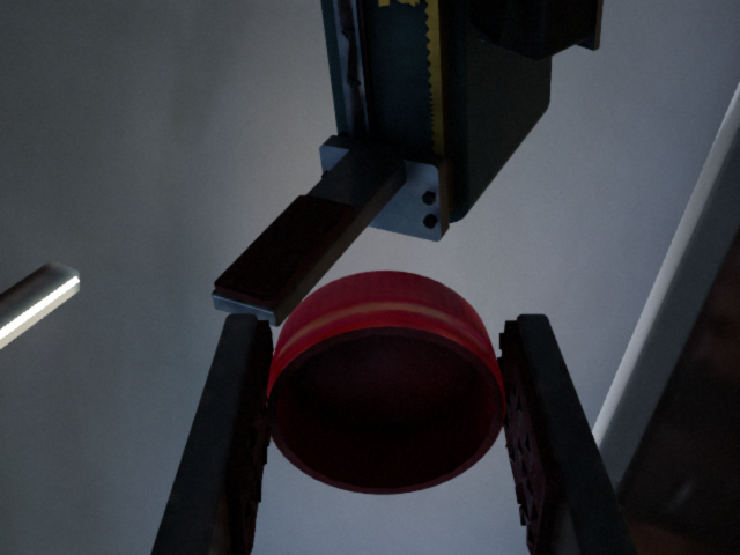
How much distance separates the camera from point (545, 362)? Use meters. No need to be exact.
about 0.14 m

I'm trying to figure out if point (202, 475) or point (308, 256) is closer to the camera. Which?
point (202, 475)

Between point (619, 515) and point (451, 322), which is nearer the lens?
point (619, 515)

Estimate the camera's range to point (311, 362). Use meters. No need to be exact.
about 0.16 m

